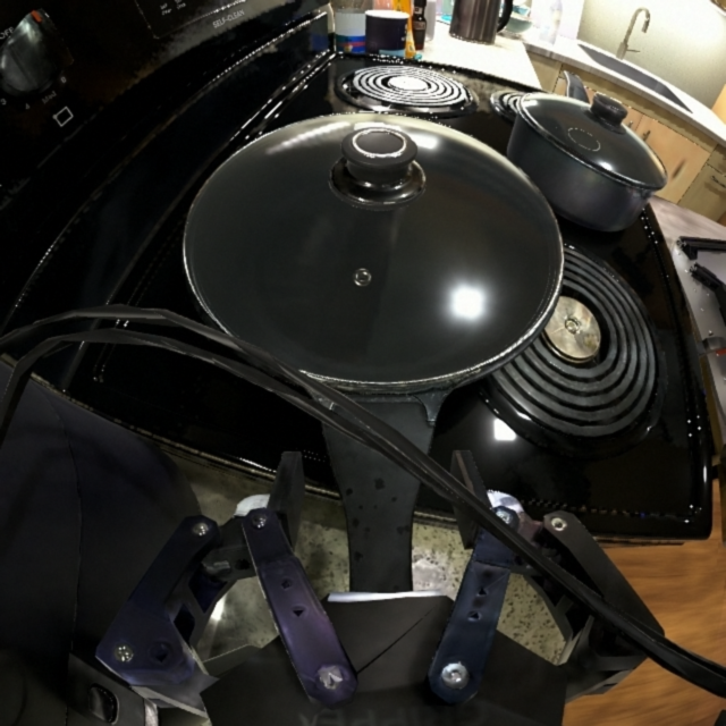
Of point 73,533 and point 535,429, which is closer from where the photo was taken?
point 73,533

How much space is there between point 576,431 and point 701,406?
16.6 centimetres

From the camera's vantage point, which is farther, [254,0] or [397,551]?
[254,0]

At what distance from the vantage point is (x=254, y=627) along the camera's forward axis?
0.22m

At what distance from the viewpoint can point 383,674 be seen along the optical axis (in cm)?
6.0

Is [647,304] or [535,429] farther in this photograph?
[647,304]

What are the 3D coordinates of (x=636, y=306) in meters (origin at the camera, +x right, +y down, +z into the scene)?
(0.273, -0.056, 0.295)

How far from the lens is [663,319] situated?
11.58 inches

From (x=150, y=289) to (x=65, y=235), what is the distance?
0.323ft

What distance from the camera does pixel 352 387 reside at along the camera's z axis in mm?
179

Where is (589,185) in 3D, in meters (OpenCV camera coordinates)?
(0.222, -0.174, 0.286)

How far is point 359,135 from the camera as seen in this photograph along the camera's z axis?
19.2cm

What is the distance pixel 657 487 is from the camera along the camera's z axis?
0.22 metres

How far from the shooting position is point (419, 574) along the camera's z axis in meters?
0.24

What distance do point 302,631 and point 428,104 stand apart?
569 millimetres

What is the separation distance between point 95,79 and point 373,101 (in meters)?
0.47

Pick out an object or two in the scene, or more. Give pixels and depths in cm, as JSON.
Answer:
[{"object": "dark grey saucepan", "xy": [555, 169], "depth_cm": 29.9}, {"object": "canister", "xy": [393, 41], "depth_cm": 53.2}, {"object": "bottle", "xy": [557, 10], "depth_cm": 77.7}]

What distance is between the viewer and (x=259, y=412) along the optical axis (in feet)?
0.80
